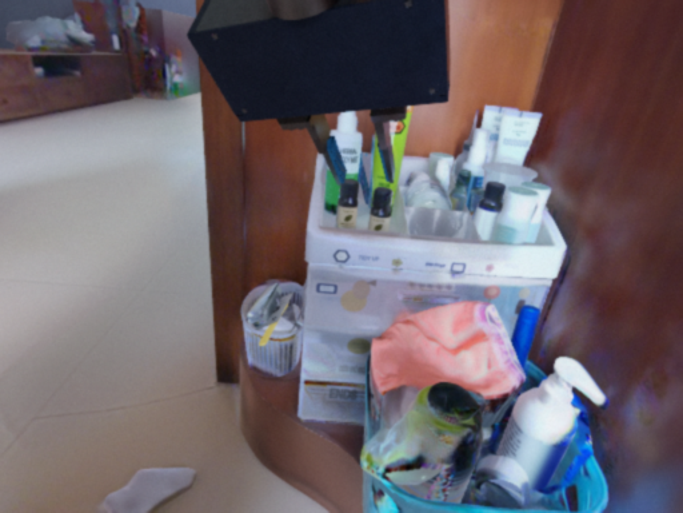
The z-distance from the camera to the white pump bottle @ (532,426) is 13 inches.
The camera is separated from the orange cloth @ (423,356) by 17 inches.
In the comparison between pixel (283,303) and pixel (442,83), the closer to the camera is pixel (442,83).
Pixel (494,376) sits 16 inches from the camera.
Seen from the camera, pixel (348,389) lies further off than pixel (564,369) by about 7 inches.
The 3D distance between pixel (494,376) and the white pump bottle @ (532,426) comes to 3 inches.
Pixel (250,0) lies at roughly 10 inches from the camera.
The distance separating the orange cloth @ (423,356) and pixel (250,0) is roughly 14 inches.
